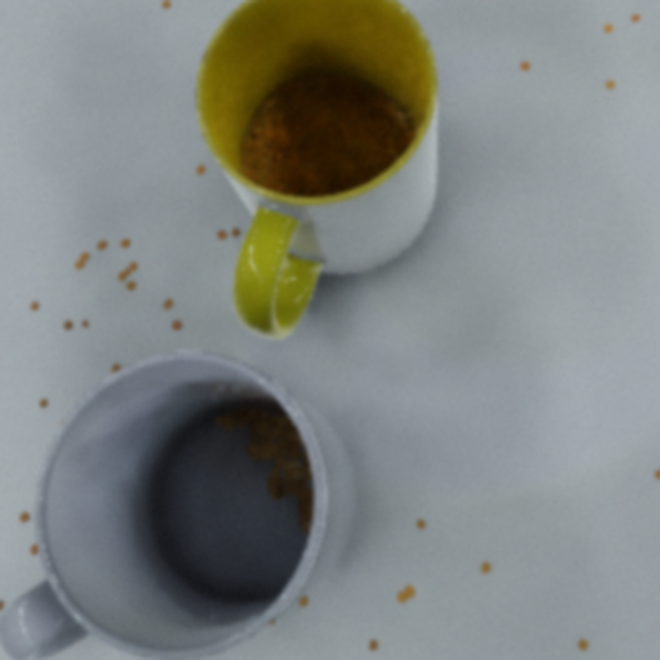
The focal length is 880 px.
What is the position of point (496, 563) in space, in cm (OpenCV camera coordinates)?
(6.4, 8.9, 34.6)

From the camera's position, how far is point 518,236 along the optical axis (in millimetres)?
367

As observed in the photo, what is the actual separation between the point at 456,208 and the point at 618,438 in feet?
0.374

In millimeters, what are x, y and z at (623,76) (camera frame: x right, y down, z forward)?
(128, -110, 373)

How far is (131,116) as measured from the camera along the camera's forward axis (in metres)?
0.401

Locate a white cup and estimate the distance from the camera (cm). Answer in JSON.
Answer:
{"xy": [323, 156], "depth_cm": 34.8}

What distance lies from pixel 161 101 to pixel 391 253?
13.3 centimetres

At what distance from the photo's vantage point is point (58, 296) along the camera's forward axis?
390 mm

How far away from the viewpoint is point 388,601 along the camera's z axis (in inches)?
13.75

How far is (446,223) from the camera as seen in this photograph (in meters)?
0.372

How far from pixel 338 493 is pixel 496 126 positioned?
179 mm

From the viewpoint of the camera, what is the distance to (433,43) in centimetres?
38.7

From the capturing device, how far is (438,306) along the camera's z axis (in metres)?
0.366

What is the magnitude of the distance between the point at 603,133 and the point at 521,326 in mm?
91

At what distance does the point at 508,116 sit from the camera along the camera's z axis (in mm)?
377
